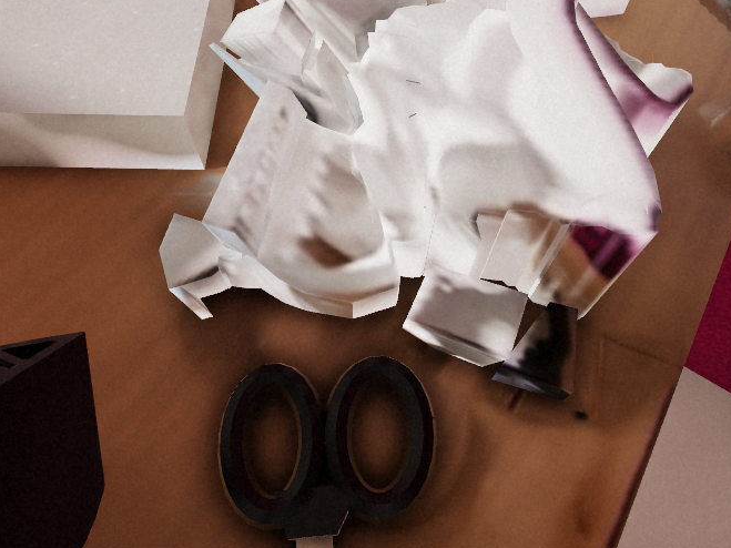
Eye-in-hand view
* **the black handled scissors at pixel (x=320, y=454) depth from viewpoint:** 0.15 m
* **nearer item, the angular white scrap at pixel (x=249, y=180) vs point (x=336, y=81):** the angular white scrap at pixel (x=249, y=180)
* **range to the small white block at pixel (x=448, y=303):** 0.16 m
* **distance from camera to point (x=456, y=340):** 0.16 m
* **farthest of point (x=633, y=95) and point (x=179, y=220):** point (x=179, y=220)
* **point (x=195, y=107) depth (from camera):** 0.20 m
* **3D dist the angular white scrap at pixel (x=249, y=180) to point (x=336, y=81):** 0.07 m
